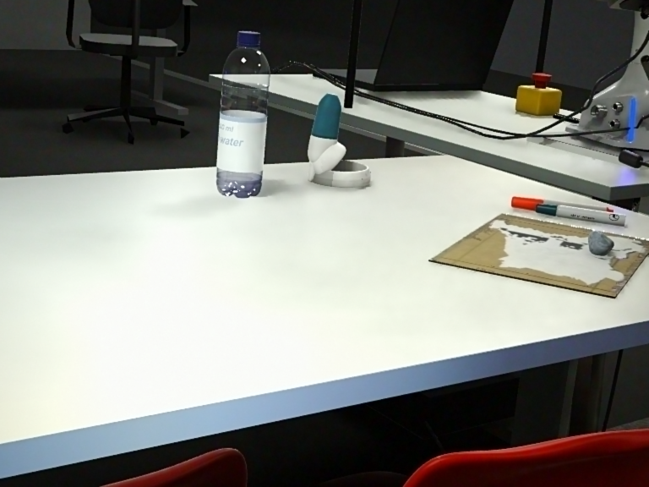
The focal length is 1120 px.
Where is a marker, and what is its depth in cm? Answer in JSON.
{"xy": [597, 215], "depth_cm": 152.8}
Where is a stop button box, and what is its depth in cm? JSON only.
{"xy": [535, 98], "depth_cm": 237.0}
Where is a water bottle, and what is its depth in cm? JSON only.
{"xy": [242, 84], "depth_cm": 144.2}
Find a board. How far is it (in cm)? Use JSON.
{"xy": [504, 254], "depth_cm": 132.3}
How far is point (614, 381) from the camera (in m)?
1.85
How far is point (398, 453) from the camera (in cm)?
246.4
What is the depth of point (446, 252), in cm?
131.1
